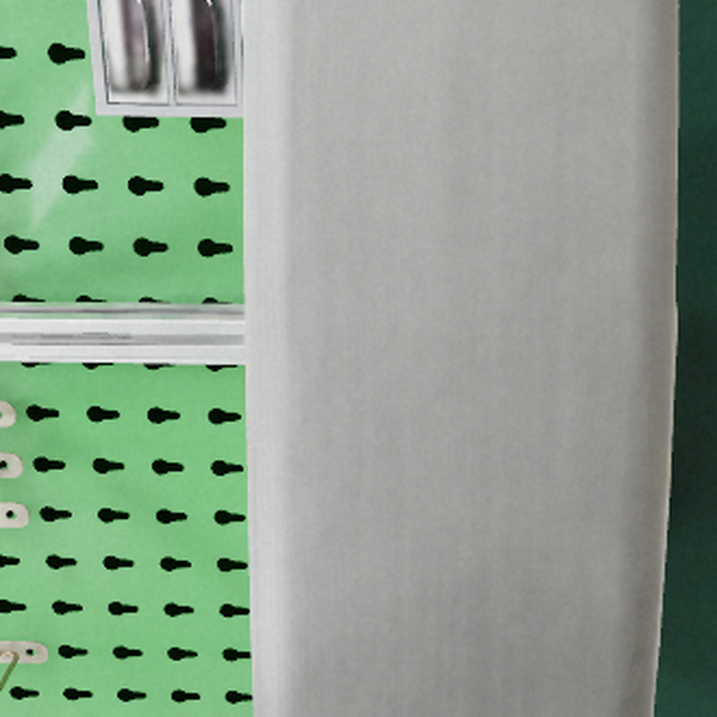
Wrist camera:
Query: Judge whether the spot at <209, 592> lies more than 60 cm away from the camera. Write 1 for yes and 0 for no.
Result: 1
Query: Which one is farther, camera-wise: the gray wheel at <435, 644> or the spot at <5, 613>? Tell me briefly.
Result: Probably the spot at <5, 613>.
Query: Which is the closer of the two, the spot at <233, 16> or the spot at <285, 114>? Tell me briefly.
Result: Going with the spot at <285, 114>.
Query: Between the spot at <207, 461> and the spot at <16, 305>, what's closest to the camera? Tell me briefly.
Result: The spot at <16, 305> is closer.
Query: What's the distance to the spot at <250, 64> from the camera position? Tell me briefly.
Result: 12.2 cm or so.
